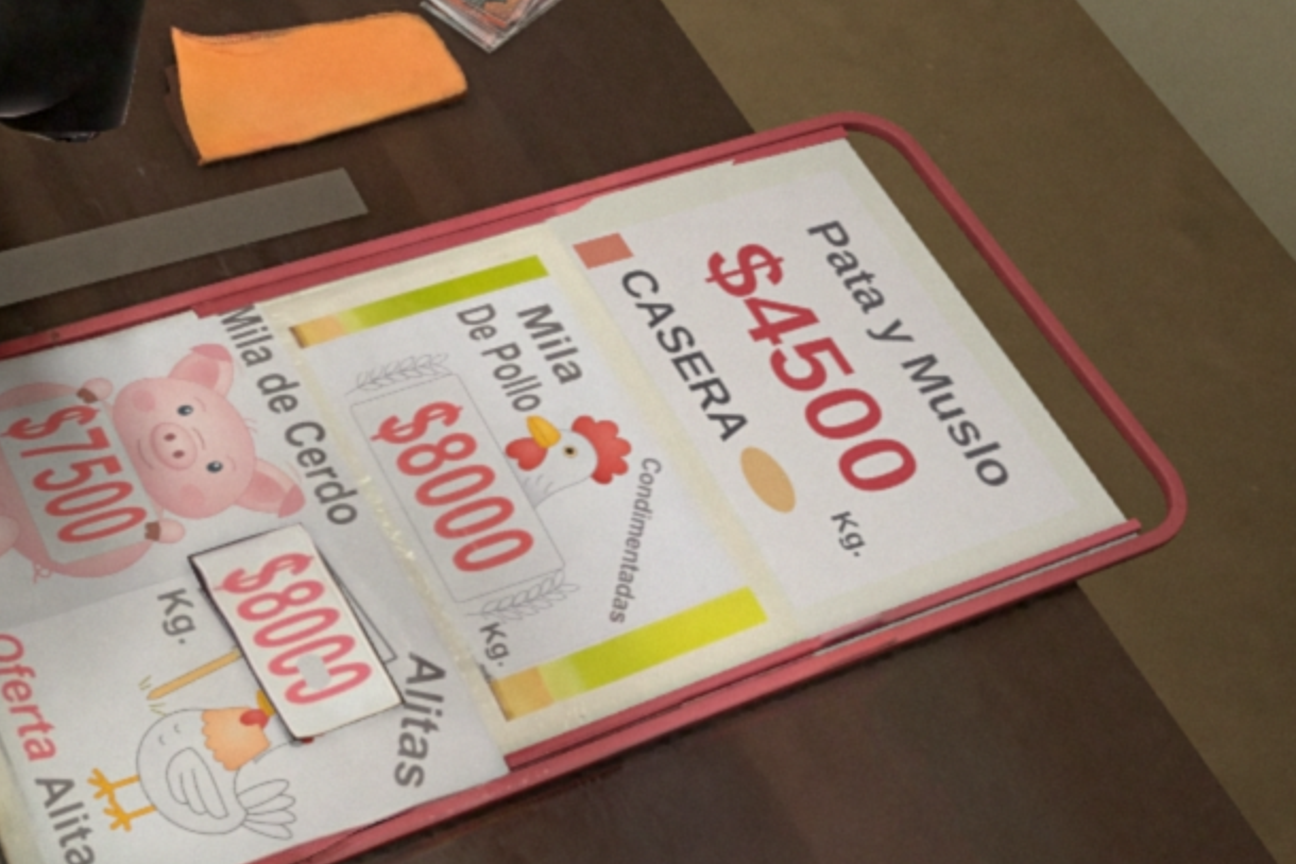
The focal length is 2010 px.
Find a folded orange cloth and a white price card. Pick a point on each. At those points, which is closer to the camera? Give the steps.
Folded orange cloth: pixel (294, 88), depth ≈ 160.6 cm
White price card: pixel (253, 595), depth ≈ 133.5 cm
Depths: 133.5 < 160.6
Answer: white price card
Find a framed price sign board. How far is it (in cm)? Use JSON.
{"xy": [876, 470], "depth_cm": 148.4}
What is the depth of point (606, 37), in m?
1.711
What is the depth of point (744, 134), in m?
1.672
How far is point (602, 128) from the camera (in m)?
1.652
